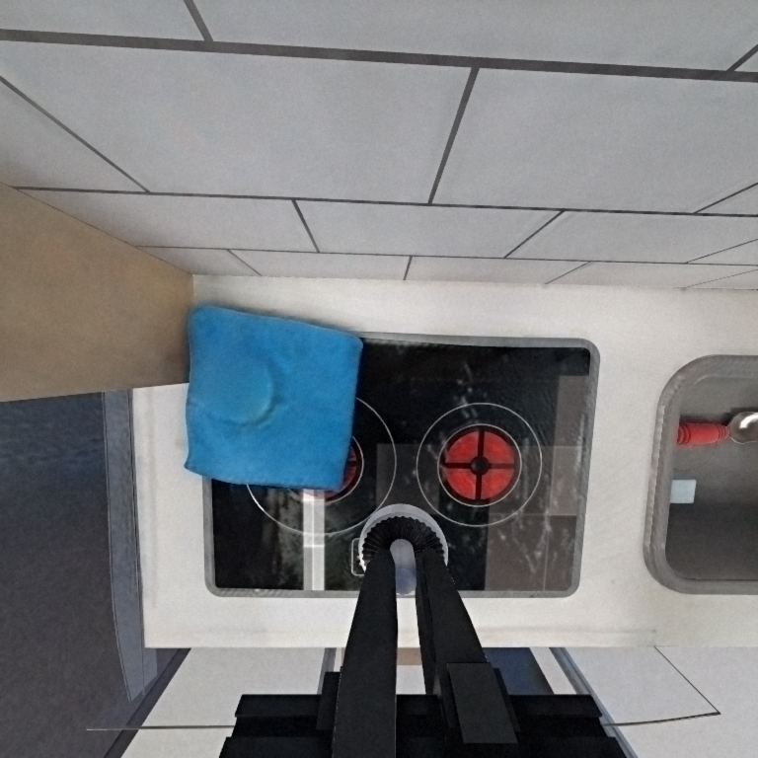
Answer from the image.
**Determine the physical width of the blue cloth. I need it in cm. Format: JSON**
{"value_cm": 11.0}

